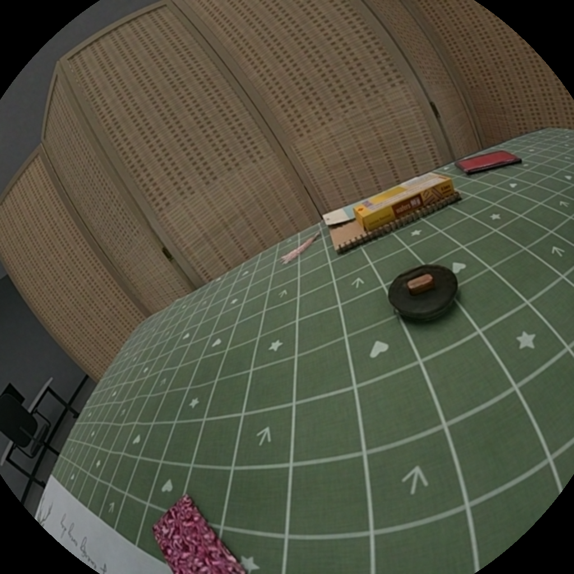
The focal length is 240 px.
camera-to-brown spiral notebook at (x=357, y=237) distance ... 30.7 cm
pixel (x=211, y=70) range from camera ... 45.9 cm
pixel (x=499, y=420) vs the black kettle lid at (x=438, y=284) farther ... the black kettle lid at (x=438, y=284)
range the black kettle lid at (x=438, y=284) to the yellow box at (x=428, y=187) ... 18.3 cm
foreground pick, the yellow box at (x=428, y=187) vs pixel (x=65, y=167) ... the yellow box at (x=428, y=187)
